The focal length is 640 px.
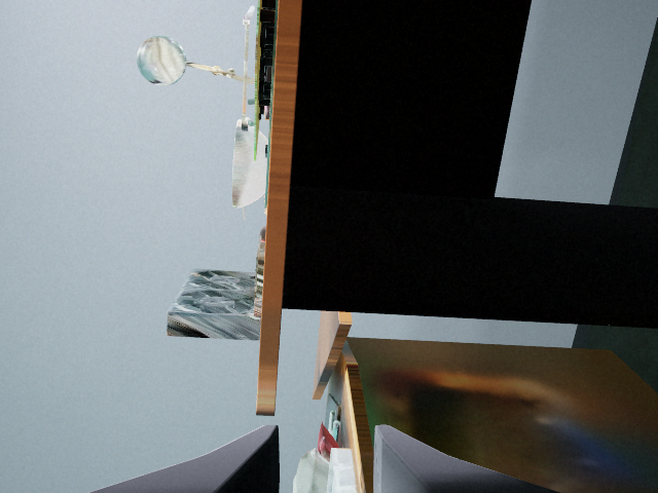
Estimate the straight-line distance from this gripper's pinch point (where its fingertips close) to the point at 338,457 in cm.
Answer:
87.1

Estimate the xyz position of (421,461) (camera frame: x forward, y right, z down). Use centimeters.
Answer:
(8.2, 1.2, 2.8)

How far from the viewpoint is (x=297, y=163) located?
1.12m

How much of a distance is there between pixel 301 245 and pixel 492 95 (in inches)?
18.40

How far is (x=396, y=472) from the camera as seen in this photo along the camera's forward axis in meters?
0.09

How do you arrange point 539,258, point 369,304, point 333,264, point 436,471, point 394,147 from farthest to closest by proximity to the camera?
1. point 394,147
2. point 539,258
3. point 333,264
4. point 369,304
5. point 436,471

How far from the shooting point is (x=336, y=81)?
42.36 inches

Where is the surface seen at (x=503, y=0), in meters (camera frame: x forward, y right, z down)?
(1.042, 0.284, -0.401)

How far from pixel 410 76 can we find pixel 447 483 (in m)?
1.06

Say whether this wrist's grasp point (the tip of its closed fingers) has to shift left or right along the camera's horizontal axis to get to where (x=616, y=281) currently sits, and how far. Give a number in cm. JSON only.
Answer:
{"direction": "right", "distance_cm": 38.3}

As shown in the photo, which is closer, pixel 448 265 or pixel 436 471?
pixel 436 471

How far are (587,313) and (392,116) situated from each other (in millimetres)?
498

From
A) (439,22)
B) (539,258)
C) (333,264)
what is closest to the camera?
(333,264)

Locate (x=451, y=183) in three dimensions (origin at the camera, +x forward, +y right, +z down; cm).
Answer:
(115.3, 22.1, -11.4)

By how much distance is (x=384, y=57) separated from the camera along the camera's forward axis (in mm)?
1065

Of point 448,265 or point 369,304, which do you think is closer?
point 369,304

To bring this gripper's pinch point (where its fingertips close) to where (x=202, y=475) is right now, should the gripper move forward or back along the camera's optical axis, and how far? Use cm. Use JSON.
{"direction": "back", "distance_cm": 4.7}

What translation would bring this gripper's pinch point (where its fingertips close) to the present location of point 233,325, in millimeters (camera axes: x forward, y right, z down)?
(514, -94, 38)

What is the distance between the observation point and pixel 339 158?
44.31 inches

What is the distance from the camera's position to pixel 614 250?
38.24 inches

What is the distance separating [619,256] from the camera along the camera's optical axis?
94.8cm

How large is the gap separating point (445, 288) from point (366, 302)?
11.1 centimetres

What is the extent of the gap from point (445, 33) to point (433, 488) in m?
1.07

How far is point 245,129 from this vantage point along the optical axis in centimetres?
77.7

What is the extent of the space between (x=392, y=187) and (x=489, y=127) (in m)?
0.20

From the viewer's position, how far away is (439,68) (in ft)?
3.53

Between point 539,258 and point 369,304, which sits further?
point 539,258
